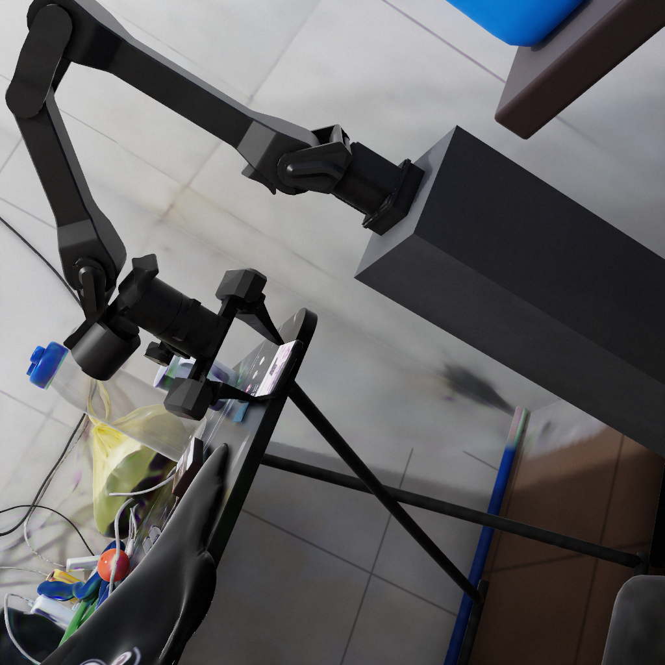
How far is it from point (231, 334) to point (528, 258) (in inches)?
34.94

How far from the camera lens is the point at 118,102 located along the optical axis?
4.999ft

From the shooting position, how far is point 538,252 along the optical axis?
97.8 cm

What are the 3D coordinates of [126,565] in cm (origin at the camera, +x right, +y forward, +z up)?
(-29.0, 133.6, -32.9)

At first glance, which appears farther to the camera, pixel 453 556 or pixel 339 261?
pixel 453 556

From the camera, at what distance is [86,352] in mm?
1048

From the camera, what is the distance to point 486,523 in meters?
1.434

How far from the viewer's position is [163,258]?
1756 mm

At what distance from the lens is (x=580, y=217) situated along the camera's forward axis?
1014mm

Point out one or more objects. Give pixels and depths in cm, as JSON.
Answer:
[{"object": "small orange ball", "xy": [105, 569], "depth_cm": 132.3}, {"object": "black smartphone", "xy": [275, 360], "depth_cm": 113.8}, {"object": "black cloth garment", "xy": [173, 581], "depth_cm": 102.2}]

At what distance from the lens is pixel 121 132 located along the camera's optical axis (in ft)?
5.216

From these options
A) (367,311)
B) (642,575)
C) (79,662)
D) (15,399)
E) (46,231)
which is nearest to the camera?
(79,662)

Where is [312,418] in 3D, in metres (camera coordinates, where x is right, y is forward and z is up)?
(-0.026, 1.261, -0.114)

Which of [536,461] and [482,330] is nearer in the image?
[482,330]

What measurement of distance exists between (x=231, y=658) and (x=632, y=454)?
745mm

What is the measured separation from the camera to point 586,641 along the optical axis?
1.425m

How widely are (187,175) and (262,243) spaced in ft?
0.632

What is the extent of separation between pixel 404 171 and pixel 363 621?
98.8 cm
